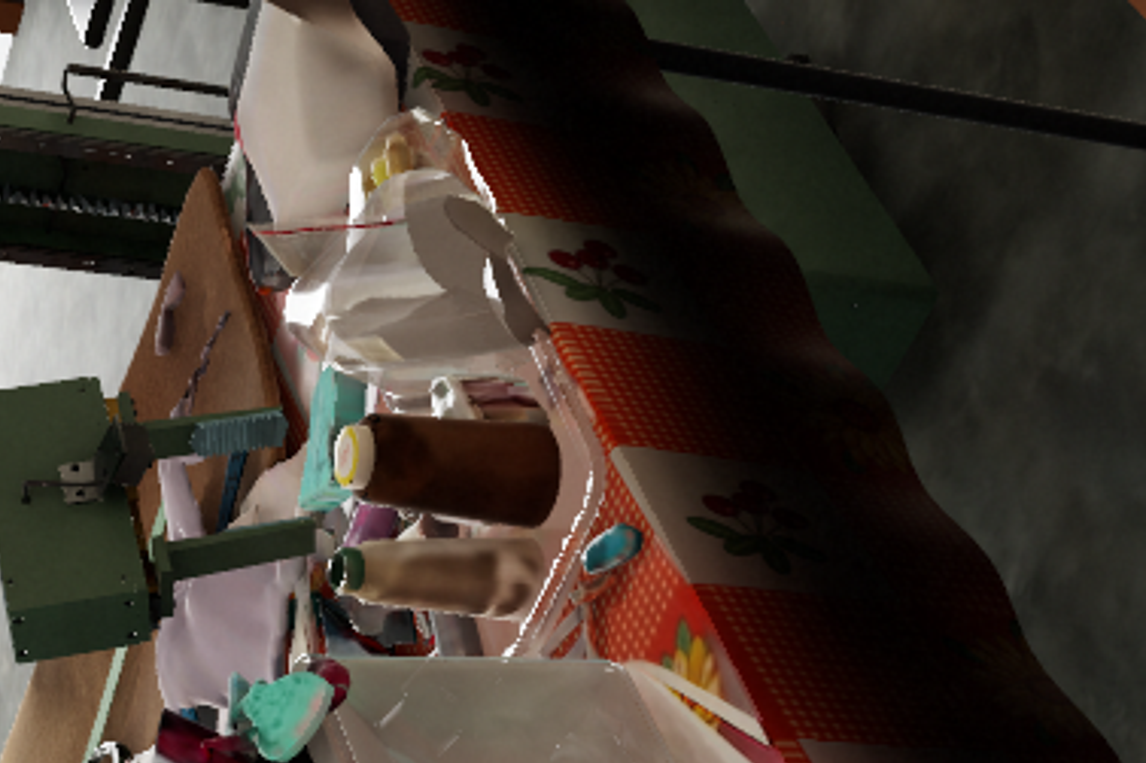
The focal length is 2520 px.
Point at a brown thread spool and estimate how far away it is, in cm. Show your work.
Location: (493, 481)
Edge pixels: (335, 456), (558, 478)
Size in pixels = √((558 − 335)² + (478 − 456)²) = 224 px
Real size ≈ 12.0 cm
Distance from the camera = focal length × real size ÷ size in pixels = 2520 × 12.0 ÷ 224 = 135.0 cm
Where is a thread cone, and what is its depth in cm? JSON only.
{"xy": [445, 582], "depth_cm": 133.4}
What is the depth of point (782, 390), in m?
1.392
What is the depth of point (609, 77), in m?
1.630
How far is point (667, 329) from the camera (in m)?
1.405
